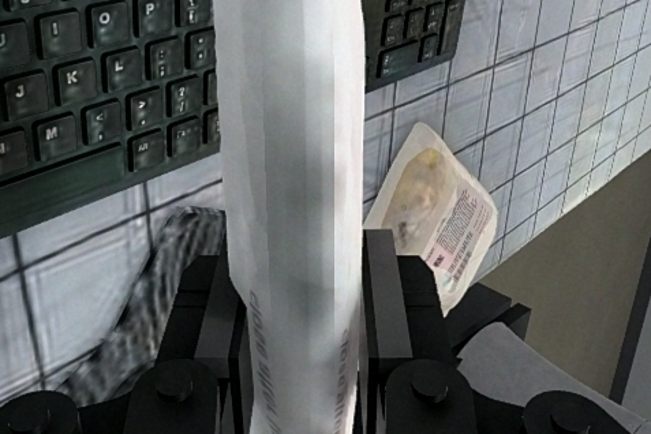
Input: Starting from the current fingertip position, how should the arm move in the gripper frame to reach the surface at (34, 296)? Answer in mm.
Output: 115 to the left, 103 down, 124 forward
